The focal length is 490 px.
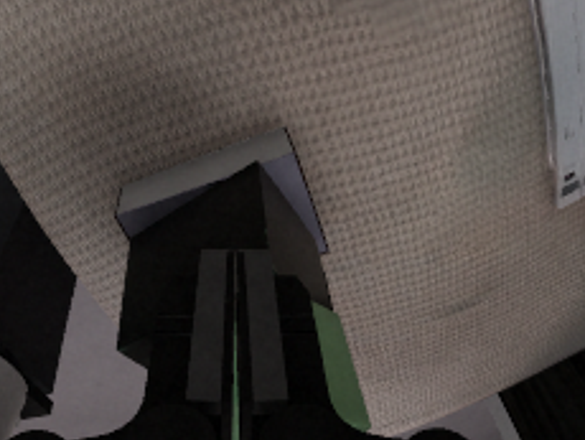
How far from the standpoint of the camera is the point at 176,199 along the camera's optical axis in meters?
0.32

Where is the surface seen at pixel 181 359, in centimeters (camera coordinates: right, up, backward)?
(-1.8, -2.3, -7.6)

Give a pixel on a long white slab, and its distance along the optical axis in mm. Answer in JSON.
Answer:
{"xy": [563, 75], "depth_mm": 342}

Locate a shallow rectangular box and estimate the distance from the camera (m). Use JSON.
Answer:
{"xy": [164, 186], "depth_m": 0.327}

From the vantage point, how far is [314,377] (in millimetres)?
76

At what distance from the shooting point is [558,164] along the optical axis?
15.55 inches

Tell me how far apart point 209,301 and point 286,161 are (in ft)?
0.78

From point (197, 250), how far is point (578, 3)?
330 mm

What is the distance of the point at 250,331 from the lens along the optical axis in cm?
7.8

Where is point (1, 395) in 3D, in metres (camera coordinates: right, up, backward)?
(-0.282, -0.181, -0.406)

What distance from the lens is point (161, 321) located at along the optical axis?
83 mm

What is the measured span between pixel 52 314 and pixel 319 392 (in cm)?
56.6

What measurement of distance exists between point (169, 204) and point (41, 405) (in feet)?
1.09

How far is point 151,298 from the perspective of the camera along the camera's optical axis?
10.38 inches

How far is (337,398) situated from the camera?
210 millimetres

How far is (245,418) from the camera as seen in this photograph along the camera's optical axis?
0.228ft
